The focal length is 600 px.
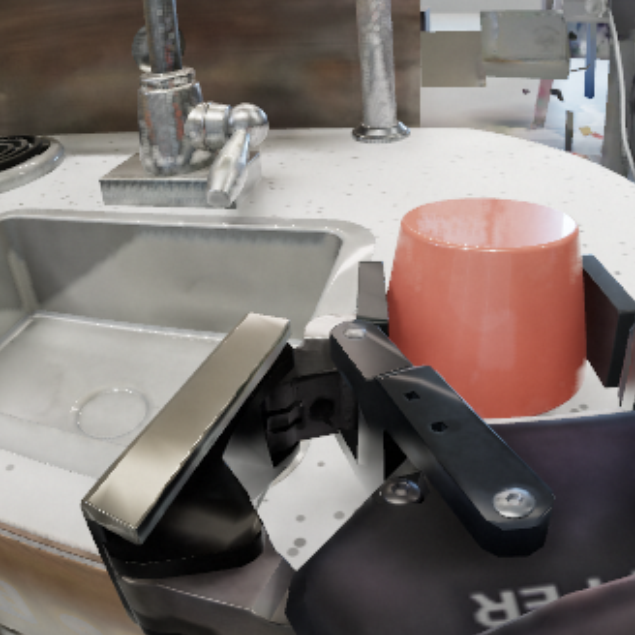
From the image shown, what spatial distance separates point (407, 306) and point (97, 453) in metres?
0.107

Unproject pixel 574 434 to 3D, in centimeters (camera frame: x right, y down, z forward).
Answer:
(4.1, 2.0, 9.1)

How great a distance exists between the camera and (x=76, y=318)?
1.218 feet

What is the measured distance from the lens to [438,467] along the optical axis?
82 mm

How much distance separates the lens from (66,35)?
46.3 cm

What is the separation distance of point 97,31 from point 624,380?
0.493m

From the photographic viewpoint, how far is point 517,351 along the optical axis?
0.131m

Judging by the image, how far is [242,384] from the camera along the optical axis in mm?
101

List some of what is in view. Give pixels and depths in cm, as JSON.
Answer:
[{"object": "tap lever", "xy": [225, 124], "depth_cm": 32.8}]

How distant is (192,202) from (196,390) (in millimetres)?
259

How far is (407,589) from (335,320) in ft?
0.253

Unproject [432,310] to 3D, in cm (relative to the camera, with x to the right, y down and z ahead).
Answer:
(2.6, -0.1, 13.6)

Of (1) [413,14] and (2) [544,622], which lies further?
(1) [413,14]

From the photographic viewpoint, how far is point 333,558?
2.98 inches

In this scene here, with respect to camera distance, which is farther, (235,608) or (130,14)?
(130,14)

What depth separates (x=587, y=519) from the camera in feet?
0.247

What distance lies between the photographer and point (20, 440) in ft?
0.601

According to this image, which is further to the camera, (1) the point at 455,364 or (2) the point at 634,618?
(1) the point at 455,364
